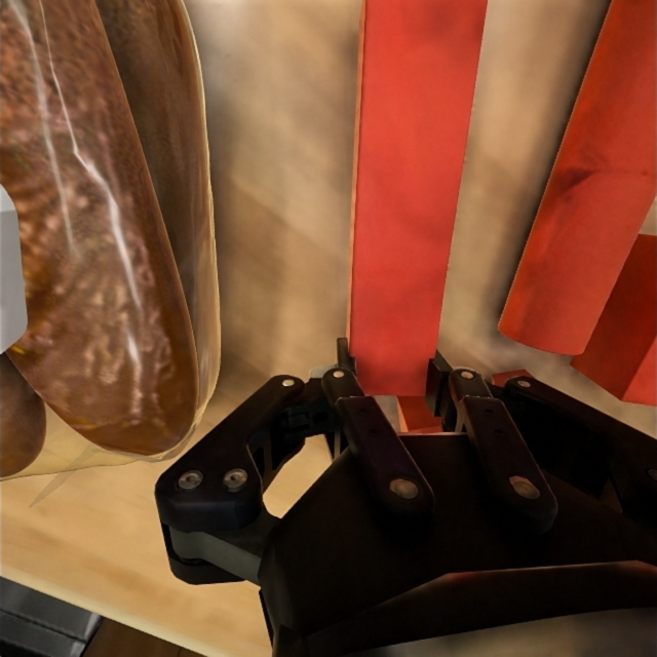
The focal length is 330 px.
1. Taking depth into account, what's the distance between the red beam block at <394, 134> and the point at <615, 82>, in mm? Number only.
82
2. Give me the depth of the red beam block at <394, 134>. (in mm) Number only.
112
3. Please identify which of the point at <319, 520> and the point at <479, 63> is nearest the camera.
point at <319, 520>
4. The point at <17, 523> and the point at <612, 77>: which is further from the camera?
point at <17, 523>
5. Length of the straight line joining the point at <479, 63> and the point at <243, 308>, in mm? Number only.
154
